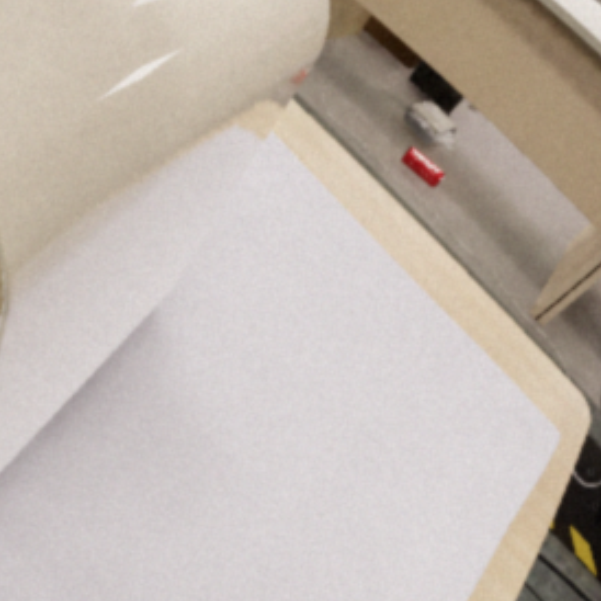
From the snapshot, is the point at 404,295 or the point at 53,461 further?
the point at 404,295

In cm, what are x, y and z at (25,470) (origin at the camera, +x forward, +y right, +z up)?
(25.0, -11.8, -7.8)

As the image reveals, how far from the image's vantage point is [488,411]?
41.6 centimetres

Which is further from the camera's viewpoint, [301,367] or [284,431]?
[301,367]

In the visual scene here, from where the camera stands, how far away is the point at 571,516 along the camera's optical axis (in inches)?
50.17

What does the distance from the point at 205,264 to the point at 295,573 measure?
0.183 m

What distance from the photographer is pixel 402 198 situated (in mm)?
1729

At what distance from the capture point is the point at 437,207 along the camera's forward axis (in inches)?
70.67

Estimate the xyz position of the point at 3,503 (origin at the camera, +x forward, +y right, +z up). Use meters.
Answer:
(0.237, -0.123, -0.091)

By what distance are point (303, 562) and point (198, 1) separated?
25.6cm

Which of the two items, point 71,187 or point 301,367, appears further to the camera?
point 301,367

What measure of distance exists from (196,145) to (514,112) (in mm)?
1541

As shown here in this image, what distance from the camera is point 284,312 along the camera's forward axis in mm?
377

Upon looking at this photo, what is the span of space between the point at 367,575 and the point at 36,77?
287 millimetres

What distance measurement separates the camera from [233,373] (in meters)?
0.335

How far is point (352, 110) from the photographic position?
1878 millimetres

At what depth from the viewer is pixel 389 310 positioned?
425 mm
